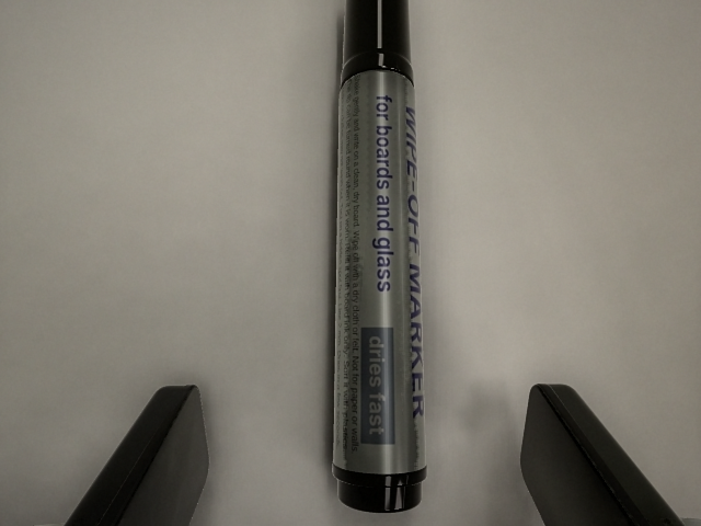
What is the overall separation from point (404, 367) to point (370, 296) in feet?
0.050

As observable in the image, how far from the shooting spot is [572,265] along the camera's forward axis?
104mm

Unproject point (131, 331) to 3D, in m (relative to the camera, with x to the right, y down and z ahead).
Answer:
(-0.052, 0.016, 0.101)

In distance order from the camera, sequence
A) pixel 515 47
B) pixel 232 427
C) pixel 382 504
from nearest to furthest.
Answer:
pixel 382 504
pixel 232 427
pixel 515 47

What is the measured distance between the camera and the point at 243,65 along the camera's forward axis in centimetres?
11.7

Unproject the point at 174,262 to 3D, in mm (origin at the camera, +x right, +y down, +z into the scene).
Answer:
(-44, 0, 105)

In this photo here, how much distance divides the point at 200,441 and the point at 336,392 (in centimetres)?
2.7

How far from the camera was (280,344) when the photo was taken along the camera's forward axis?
0.330 ft

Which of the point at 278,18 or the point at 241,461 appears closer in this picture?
the point at 241,461

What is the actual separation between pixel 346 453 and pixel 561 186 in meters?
0.083

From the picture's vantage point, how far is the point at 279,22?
0.120 m

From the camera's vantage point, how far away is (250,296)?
10.3 centimetres

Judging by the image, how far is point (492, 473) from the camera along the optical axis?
94 millimetres

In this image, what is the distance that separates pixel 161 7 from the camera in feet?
0.399

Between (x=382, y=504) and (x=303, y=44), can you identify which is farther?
(x=303, y=44)

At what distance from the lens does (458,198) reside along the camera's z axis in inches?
4.26

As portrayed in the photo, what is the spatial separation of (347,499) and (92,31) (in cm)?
13.8
